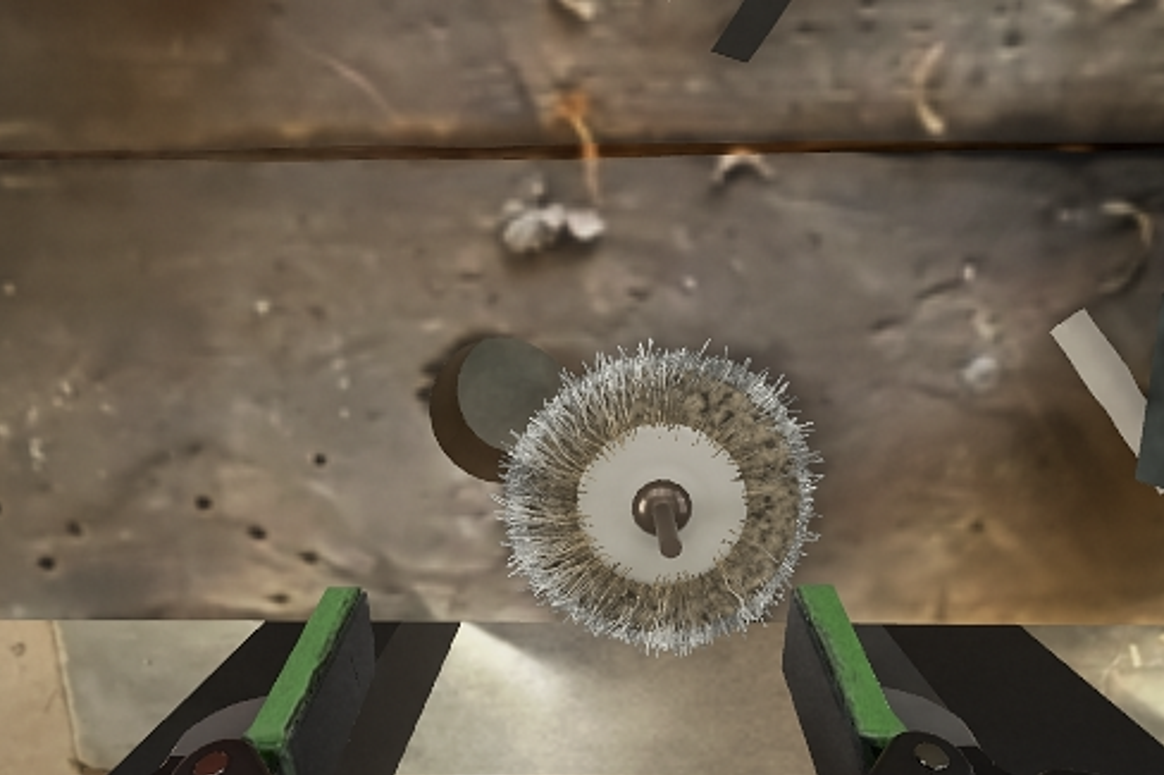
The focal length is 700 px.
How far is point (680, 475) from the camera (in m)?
0.214
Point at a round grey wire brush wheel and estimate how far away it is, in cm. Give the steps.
Pixel: (716, 473)
Edge pixels: (503, 478), (813, 517)
Size in the image = √((813 - 503)² + (517 - 478)²) = 312 px
Actual size ≈ 9.8 cm
Distance from the camera = focal length × actual size / size in the image = 700 × 9.8 / 312 = 22.0 cm
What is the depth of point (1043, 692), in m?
0.572
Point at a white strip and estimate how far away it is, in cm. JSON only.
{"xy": [1124, 392], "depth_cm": 21.6}
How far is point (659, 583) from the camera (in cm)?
22.2
